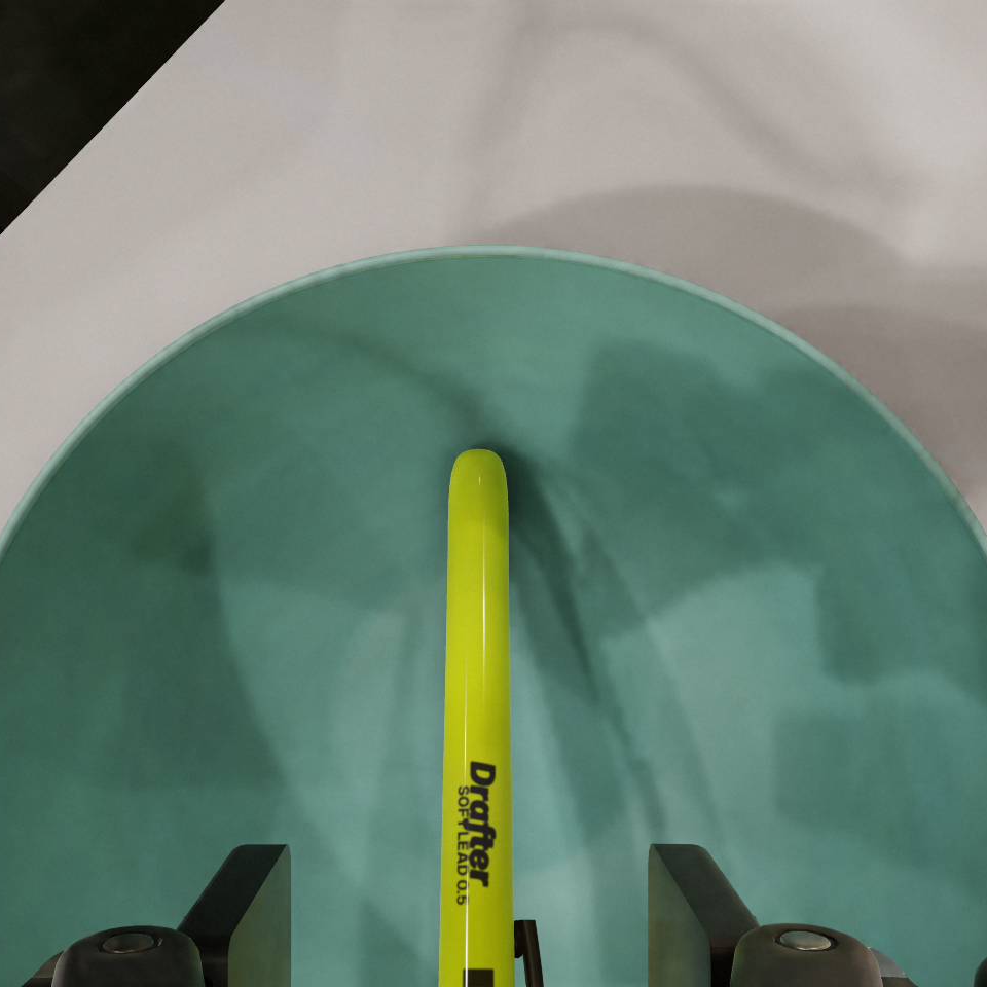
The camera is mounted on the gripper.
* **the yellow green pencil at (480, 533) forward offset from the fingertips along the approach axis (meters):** 0.063
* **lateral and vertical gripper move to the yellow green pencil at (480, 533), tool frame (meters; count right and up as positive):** (0.002, 0.051)
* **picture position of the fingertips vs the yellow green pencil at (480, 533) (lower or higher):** lower
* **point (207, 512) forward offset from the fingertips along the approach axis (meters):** 0.069
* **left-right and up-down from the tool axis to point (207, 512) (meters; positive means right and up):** (-0.050, 0.055)
